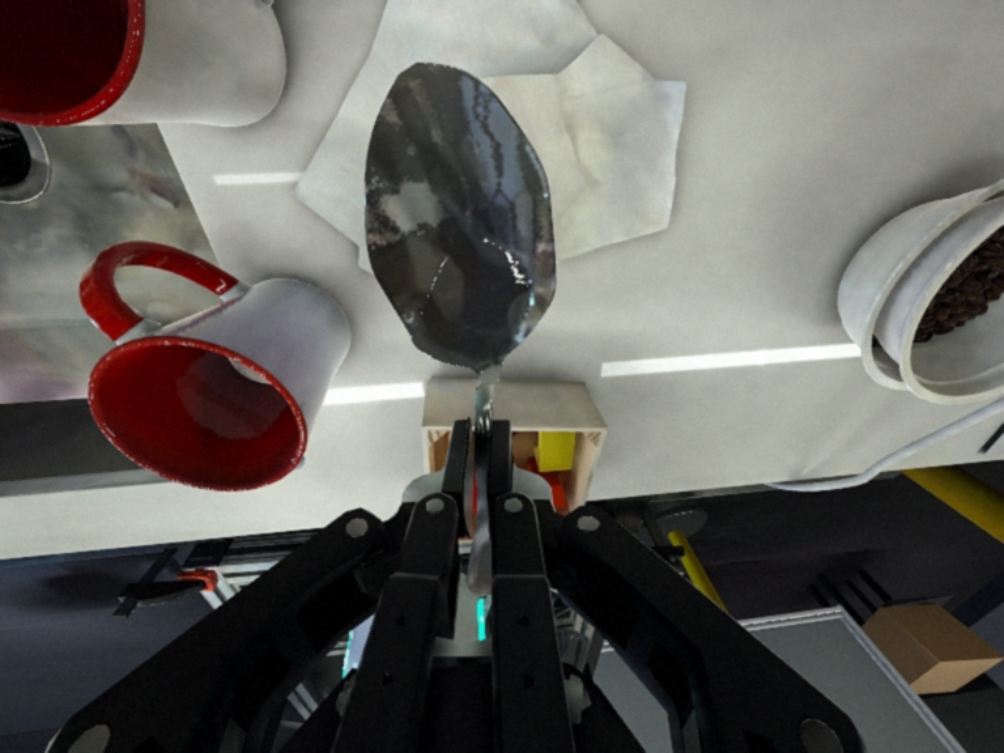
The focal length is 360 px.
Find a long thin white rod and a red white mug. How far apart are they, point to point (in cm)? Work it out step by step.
Long thin white rod: pixel (957, 426), depth ~ 29.4 cm
Red white mug: pixel (225, 433), depth ~ 20.8 cm
Difference across the image ~ 53.6 cm
Depth difference = 29.4 - 20.8 = 8.6 cm
Total distance = sqrt(difference across the image**2 + depth difference**2) = sqrt(53.6**2 + 8.6**2) = 54.3 cm
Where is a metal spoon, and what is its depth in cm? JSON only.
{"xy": [459, 213], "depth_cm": 9.5}
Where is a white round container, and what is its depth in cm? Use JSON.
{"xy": [856, 288], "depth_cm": 25.7}
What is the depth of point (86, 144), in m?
0.332
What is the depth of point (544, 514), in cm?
9.8
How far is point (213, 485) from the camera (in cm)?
18.6
